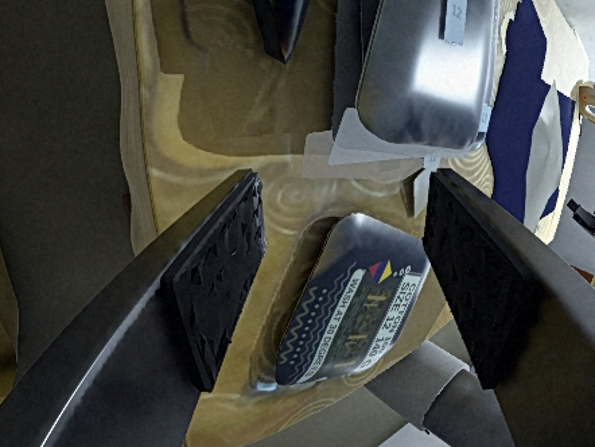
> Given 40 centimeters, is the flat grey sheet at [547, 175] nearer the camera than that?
No
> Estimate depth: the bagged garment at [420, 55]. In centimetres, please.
Estimated at 21.5 centimeters.
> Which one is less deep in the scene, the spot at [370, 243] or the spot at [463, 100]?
That would be the spot at [463, 100].
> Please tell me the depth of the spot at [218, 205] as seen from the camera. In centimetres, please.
Estimated at 6.4 centimeters.
